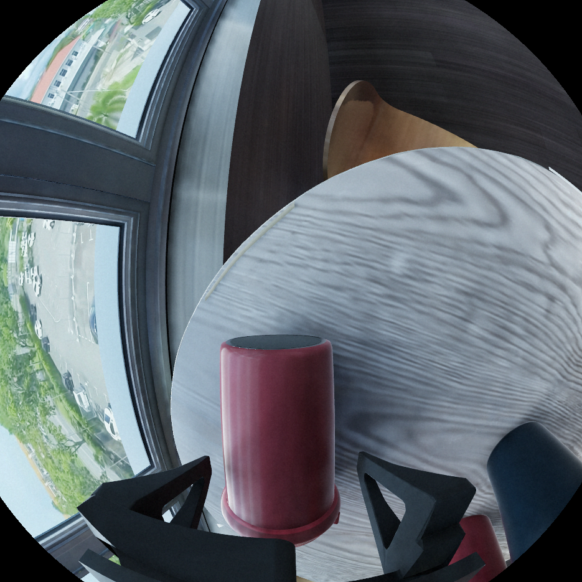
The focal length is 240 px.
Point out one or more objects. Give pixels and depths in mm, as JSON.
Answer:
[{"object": "red cup", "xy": [286, 472], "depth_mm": 96}]

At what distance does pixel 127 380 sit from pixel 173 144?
0.375m

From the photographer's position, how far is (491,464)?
0.344 ft

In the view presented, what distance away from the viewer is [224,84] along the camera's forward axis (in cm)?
28.5

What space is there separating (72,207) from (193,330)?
0.703 ft

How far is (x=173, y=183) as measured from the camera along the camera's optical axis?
0.321m

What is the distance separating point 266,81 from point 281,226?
0.425 metres

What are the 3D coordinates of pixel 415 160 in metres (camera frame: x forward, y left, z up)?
(0.130, -0.084, 0.089)

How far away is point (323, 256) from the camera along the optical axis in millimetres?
155

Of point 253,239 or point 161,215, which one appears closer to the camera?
point 253,239

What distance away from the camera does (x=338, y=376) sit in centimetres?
15.5

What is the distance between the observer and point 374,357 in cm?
14.7

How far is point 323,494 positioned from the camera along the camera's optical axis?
103mm

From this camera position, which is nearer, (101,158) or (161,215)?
(101,158)

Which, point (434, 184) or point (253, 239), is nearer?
point (434, 184)

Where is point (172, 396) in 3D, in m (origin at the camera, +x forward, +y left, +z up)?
(0.210, 0.123, -0.108)

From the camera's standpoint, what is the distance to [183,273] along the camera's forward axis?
320 mm

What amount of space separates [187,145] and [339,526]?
544 mm
